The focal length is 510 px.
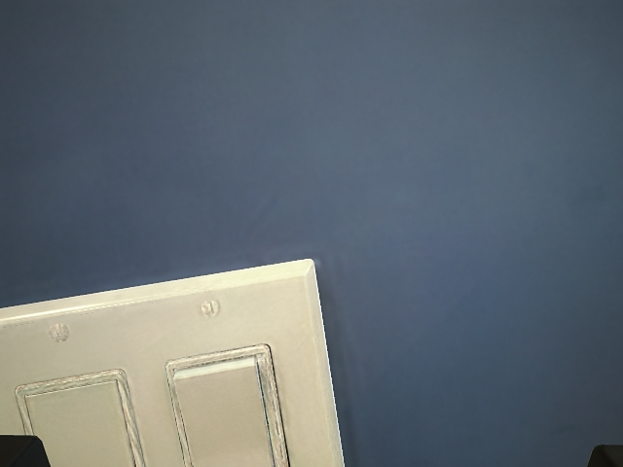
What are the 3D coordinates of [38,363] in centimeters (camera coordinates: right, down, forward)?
(-8.4, 4.0, 15.7)

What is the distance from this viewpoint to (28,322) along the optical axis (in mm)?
155

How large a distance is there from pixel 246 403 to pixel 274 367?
14 mm

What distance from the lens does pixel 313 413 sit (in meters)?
0.17

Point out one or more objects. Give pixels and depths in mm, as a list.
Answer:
- light switch rocker (213,396): 159 mm

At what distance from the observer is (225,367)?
15.8 centimetres

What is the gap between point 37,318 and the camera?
15.5 cm

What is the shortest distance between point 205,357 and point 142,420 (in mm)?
29

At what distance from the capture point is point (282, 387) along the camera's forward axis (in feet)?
0.54

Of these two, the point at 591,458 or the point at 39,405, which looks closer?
the point at 591,458

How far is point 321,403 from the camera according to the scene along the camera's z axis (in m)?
0.17

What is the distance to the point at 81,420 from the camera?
15.9 cm

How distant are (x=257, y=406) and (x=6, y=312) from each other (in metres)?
0.08

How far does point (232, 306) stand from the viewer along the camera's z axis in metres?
0.16

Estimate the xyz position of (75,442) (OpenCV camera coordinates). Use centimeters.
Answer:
(-7.4, 6.6, 16.0)

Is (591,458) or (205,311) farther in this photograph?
(205,311)

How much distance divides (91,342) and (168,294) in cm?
2.8
